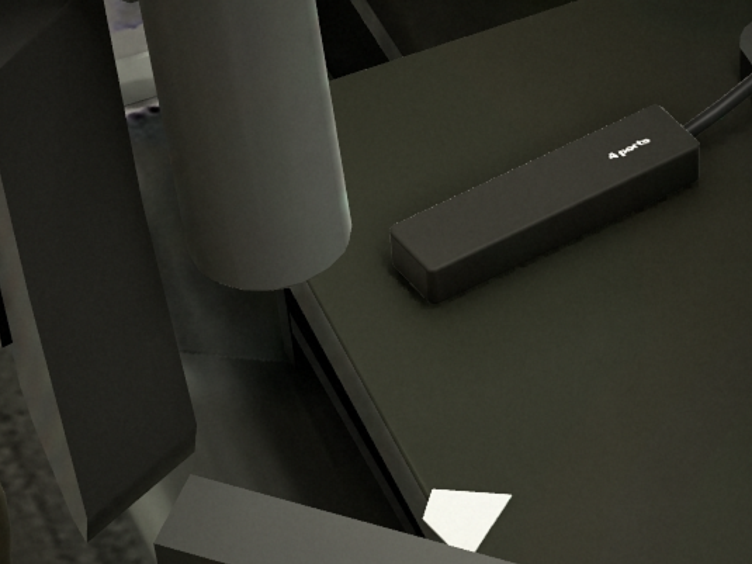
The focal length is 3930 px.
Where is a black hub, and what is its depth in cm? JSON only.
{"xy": [626, 183], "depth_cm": 114.4}
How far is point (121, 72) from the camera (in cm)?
244.2
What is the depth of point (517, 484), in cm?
108.7
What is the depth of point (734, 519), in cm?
107.6
